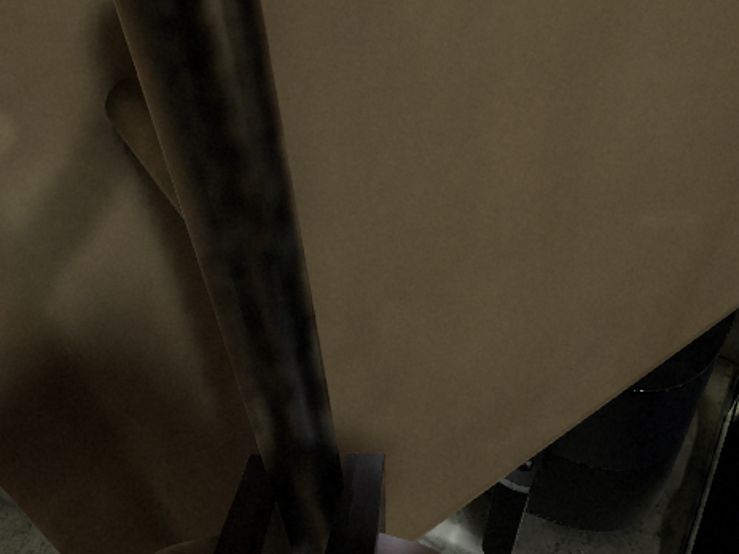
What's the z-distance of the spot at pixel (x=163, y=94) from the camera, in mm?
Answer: 72
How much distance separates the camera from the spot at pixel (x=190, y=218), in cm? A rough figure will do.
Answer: 9
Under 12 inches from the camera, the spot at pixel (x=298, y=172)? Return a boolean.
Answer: True
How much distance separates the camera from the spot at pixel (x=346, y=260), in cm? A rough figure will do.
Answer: 16
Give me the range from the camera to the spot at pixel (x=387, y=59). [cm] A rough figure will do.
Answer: 13
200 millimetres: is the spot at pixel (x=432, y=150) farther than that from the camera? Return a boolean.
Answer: False
